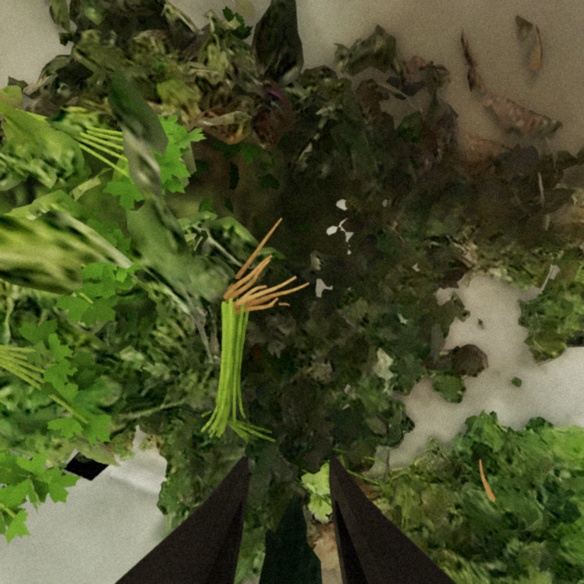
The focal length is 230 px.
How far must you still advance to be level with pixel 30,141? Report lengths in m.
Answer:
About 0.027 m
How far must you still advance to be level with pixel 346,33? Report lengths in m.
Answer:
About 0.066 m
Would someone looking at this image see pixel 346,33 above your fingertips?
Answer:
Yes
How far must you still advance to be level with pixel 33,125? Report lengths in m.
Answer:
About 0.024 m
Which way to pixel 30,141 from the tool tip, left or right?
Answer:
Left
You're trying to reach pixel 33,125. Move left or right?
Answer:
Left
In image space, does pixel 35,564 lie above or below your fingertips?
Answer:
Below
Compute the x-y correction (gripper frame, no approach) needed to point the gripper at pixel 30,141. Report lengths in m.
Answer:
Left: 0.126 m, up: 0.152 m
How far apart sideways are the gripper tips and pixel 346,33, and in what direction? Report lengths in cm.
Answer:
Right: 3.5 cm
